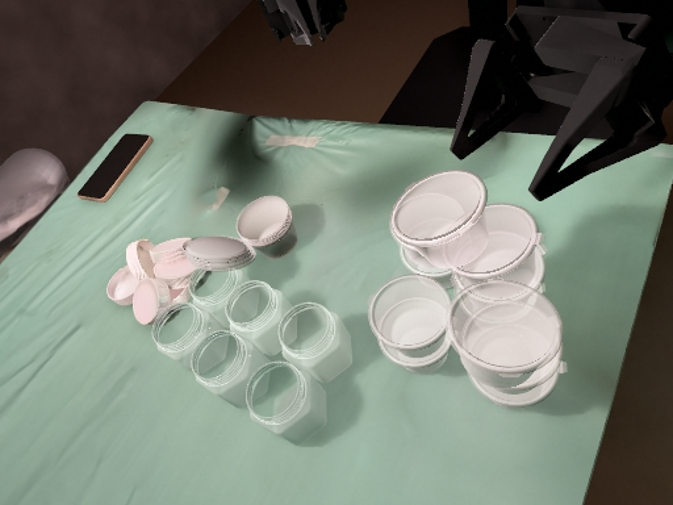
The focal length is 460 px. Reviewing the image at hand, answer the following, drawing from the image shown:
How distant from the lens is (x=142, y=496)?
1.476 feet

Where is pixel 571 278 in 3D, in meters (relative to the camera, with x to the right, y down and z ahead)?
(0.230, 0.025, 0.446)

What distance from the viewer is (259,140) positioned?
2.432 feet

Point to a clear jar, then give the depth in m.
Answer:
(299, 334), 0.480 m

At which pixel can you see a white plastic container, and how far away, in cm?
(421, 212), 33.5 cm

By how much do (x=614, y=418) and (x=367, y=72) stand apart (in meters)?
1.420

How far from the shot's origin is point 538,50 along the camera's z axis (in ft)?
0.938

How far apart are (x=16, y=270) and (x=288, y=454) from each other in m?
0.586

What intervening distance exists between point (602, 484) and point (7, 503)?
35.15 inches

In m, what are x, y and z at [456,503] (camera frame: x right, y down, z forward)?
(0.097, 0.201, 0.366)

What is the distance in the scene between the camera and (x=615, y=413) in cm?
86.0

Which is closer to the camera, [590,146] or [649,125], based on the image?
[649,125]

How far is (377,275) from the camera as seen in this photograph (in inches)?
20.36

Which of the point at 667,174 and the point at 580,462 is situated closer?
the point at 580,462

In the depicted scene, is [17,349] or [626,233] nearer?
[626,233]

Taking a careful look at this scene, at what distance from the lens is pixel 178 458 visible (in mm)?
462

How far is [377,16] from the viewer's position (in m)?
1.999

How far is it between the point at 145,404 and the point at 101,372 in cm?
8.9

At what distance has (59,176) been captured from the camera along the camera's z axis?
0.976 meters
